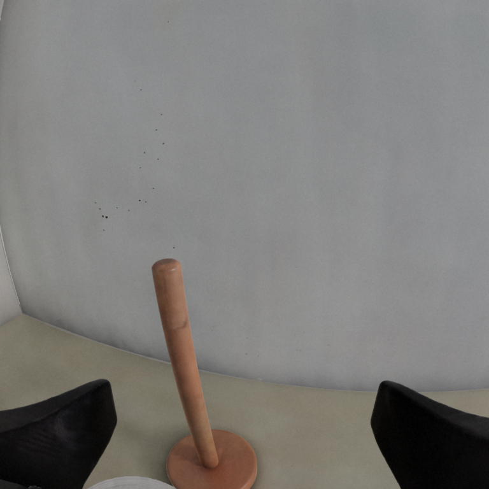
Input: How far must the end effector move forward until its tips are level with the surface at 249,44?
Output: 11.2 in
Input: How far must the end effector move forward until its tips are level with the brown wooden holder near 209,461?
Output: 8.1 in
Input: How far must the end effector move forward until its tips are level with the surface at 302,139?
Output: 11.8 in
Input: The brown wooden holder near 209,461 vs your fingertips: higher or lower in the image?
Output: lower
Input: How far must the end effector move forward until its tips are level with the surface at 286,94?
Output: 11.4 in
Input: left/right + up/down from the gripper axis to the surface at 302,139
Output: right by 2.8 in and up by 7.5 in
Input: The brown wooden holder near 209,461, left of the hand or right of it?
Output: left
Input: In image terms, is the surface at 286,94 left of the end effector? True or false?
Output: false
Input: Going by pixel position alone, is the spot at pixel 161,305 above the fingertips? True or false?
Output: true
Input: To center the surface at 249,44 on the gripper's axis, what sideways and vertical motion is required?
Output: left by 0.1 in and up by 13.4 in
